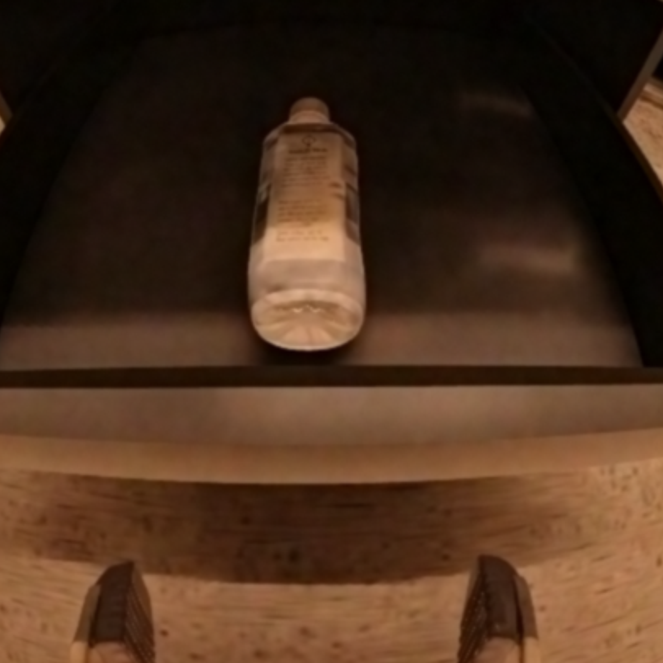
<question>From the camera, how far is the spot at pixel [252, 376]?</question>
<answer>The depth is 155 mm.</answer>
<question>From the camera, how far is the drawer at pixel [538, 363]?</question>
<answer>The depth is 248 mm.</answer>
<question>From the camera, how far is the spot at pixel [240, 296]?</question>
<answer>The depth is 261 mm.</answer>
